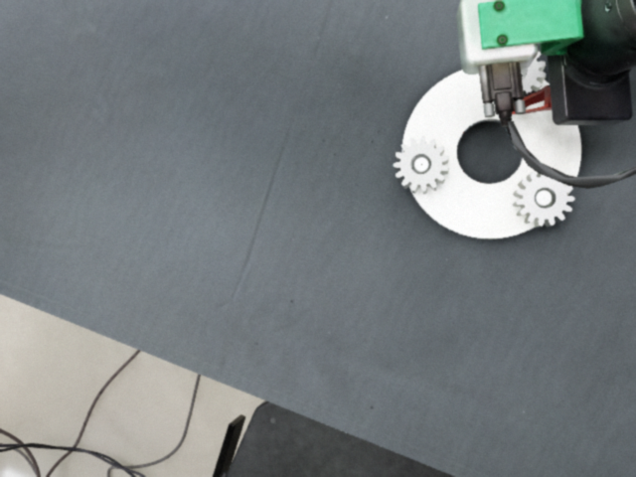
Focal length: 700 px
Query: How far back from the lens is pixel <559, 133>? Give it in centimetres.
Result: About 54.1 centimetres
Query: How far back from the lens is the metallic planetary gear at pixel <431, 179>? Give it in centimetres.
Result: About 53.1 centimetres
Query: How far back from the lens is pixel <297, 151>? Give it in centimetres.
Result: About 58.5 centimetres
